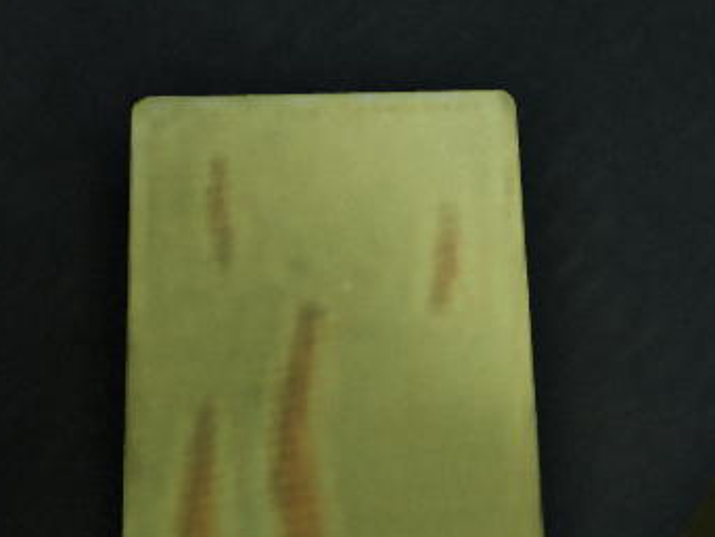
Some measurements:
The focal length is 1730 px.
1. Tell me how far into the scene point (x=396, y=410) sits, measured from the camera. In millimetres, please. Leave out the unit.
106
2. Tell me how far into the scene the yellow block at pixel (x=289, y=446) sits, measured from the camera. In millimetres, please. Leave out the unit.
105
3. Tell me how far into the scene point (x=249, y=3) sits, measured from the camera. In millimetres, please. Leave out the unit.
127
